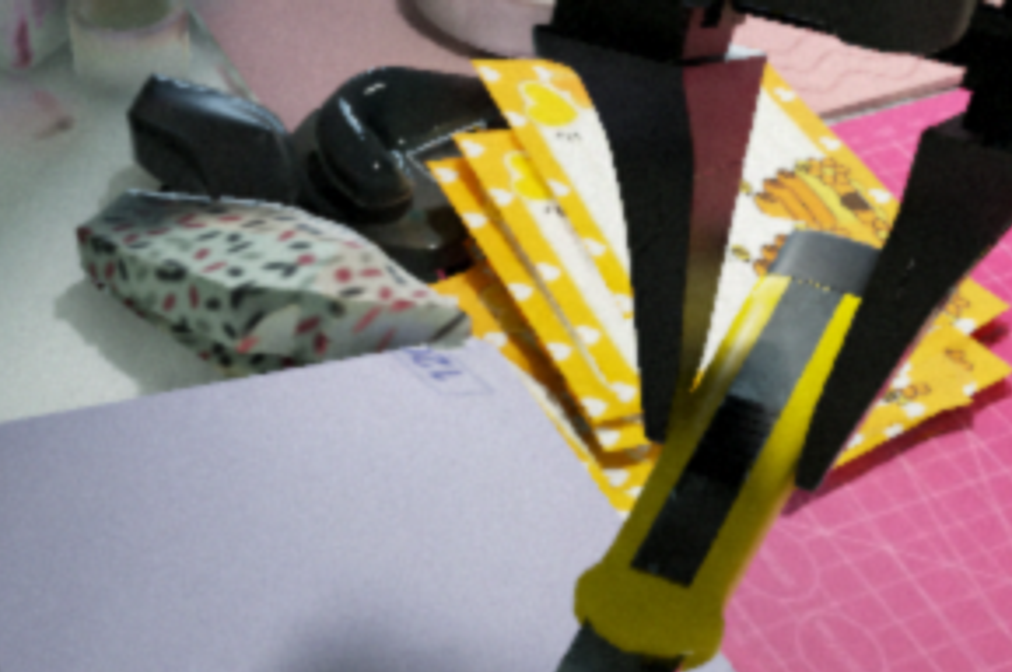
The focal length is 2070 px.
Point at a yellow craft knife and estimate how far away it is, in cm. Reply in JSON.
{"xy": [723, 432], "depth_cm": 37.5}
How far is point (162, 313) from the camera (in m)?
0.52
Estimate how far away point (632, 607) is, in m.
0.35
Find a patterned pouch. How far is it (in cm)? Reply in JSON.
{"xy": [313, 306], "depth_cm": 49.0}
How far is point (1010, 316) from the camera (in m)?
0.53
